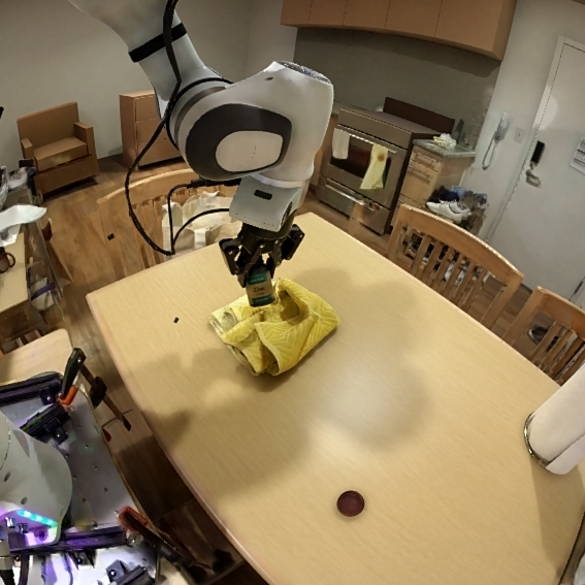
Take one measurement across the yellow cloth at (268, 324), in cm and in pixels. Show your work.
True size ≈ 19.8 cm
Edge pixels: (234, 356), (307, 290)
Size in the image = √((307 − 234)² + (356 − 290)²) = 98 px
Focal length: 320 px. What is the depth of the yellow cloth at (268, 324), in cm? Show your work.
Depth = focal length × true size / size in the image = 320 × 19.8 / 98 = 64.7 cm
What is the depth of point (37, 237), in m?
1.31
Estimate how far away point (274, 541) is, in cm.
36.4
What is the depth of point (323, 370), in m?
0.60
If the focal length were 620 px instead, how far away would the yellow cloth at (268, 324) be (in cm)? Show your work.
Depth = focal length × true size / size in the image = 620 × 19.8 / 98 = 125.3 cm
